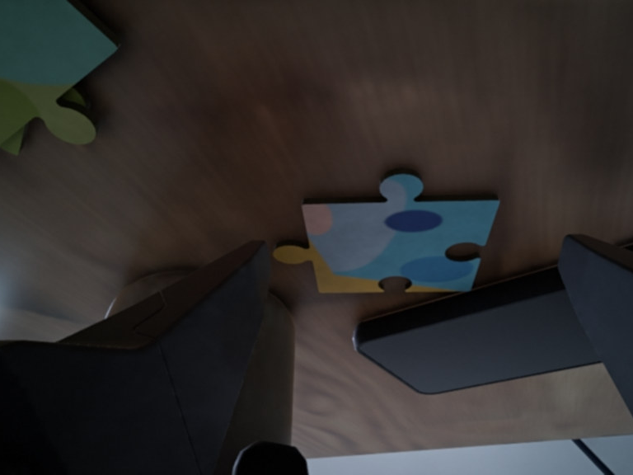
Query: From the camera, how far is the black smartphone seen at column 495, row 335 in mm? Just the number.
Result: 170
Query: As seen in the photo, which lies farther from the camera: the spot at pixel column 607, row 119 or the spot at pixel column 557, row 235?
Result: spot at pixel column 557, row 235
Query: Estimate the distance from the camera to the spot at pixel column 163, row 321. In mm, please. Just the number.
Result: 71
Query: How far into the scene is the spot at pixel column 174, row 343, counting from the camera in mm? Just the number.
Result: 70
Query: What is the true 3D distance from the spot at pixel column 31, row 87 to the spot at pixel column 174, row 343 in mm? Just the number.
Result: 68
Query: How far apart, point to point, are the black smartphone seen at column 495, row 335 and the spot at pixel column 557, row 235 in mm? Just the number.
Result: 54
